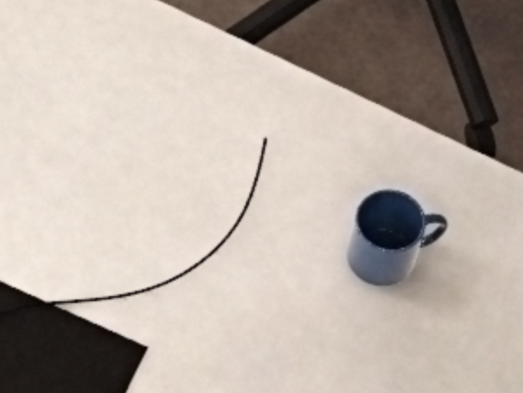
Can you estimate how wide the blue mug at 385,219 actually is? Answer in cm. About 12 cm.
